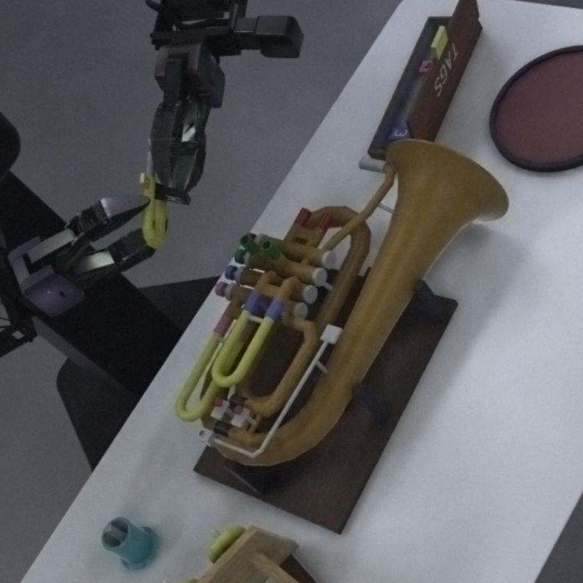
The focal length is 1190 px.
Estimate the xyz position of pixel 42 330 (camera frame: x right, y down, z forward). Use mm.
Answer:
(-428, 66, 2056)

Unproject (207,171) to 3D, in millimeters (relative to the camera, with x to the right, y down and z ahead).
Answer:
(-208, -298, 2956)

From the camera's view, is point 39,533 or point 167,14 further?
point 39,533

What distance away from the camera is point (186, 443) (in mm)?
1512

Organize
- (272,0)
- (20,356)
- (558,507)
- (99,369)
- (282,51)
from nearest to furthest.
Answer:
(558,507), (282,51), (99,369), (20,356), (272,0)

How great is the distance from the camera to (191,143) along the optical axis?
1.37 meters

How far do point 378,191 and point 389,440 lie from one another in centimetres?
28.9

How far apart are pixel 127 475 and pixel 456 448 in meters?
0.45

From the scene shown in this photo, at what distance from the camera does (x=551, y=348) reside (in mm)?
1333

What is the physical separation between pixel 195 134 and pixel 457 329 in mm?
381

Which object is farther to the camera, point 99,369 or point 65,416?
point 65,416

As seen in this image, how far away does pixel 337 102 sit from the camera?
170.9cm

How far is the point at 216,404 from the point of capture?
1272mm

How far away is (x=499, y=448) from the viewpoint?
4.261 feet

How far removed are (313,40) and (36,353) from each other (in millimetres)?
1043

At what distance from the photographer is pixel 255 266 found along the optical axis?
1.44 metres

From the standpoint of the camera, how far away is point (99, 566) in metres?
1.48
